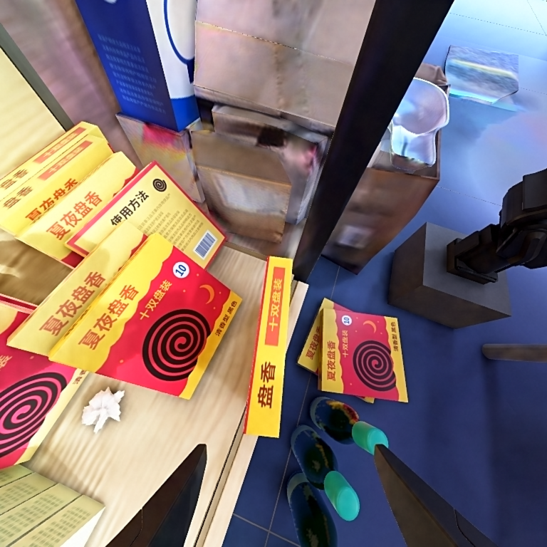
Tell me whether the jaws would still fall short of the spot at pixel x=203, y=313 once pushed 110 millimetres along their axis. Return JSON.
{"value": true}
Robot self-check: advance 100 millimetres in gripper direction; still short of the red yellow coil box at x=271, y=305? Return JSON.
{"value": false}
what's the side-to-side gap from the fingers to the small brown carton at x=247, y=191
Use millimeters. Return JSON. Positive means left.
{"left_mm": 42}
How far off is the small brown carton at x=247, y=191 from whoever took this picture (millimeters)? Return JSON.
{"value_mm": 268}
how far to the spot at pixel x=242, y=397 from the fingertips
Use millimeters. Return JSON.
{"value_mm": 165}
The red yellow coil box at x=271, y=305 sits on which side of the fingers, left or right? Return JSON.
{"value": "left"}
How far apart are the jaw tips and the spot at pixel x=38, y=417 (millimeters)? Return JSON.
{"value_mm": 272}
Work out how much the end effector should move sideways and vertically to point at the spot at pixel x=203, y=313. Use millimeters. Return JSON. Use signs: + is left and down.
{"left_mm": 92, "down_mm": -30}
